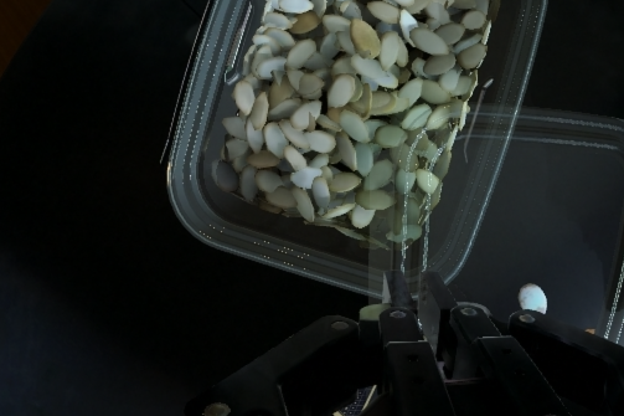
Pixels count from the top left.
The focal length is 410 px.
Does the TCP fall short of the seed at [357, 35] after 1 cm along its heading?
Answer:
yep
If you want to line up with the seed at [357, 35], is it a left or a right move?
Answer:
left
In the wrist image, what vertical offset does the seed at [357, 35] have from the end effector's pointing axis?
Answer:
That's 11.0 cm up, gripper frame.
